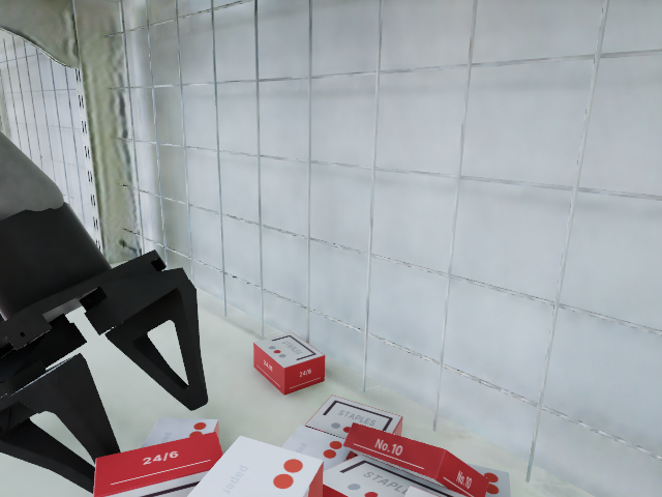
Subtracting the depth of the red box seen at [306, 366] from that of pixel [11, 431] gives -158 millimetres.
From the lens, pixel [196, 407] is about 306 millimetres away.
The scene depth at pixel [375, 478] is 222 millimetres.
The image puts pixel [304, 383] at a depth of 382 millimetres.
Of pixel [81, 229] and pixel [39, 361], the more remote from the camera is pixel [81, 229].
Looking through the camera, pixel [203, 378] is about 303 millimetres away.
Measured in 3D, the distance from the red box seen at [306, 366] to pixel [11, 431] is 205 millimetres.
